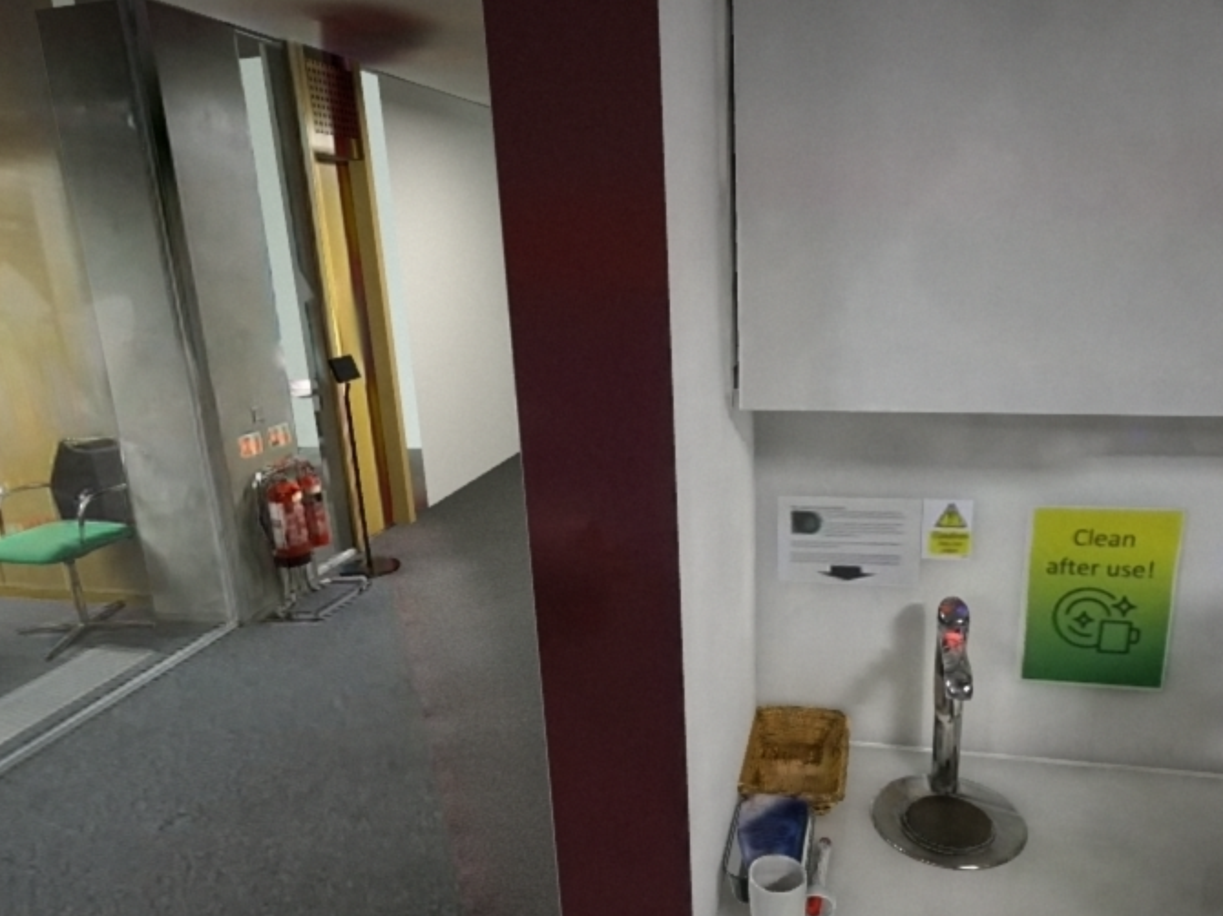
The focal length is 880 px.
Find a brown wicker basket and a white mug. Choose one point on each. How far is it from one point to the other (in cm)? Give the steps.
Brown wicker basket: pixel (798, 741), depth ~ 150.9 cm
White mug: pixel (787, 885), depth ~ 109.9 cm
Gap across the image ~ 10.4 cm
Depth gap = 150.9 - 109.9 = 41.0 cm
Straight-line distance = sqrt(gap across the image**2 + depth gap**2) = sqrt(10.4**2 + 41.0**2) = 42.3 cm
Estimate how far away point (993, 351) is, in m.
0.992
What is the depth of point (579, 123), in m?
0.763
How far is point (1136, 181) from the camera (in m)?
0.907
